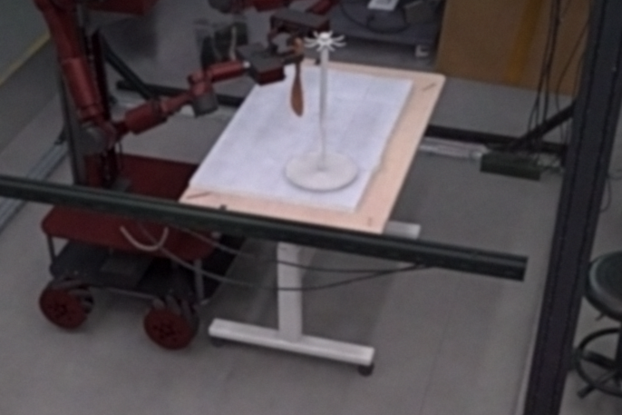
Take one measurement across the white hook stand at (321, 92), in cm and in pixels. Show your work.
Real size ≈ 44.7 cm
Edges: (321, 33), (321, 192)
Apparent size = 192 − 33 = 159 px
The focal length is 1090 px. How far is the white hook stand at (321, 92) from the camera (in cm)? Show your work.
Distance from the camera = focal length × real size ÷ apparent size = 1090 × 44.7 ÷ 159 = 306.4 cm
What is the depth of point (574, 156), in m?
2.013
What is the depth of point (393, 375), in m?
3.477
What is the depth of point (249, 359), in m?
3.567
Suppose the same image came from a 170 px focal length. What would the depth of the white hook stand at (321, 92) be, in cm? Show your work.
Distance from the camera = focal length × real size ÷ apparent size = 170 × 44.7 ÷ 159 = 47.8 cm
